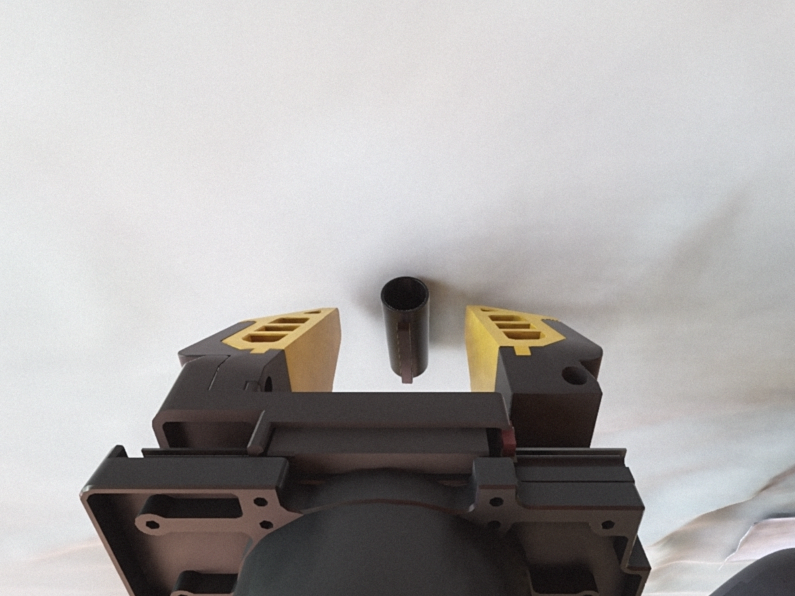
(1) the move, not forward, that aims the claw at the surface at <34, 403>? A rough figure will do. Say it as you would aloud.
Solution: left: nineteen centimetres and down: seven centimetres
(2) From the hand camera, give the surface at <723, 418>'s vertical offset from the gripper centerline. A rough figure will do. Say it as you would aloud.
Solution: down: nine centimetres
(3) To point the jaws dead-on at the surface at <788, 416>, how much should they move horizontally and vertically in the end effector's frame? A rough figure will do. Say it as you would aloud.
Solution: right: twenty-one centimetres and down: nine centimetres
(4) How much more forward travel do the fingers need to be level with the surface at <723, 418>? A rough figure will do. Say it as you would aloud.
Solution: five centimetres
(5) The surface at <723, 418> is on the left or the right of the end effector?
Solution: right
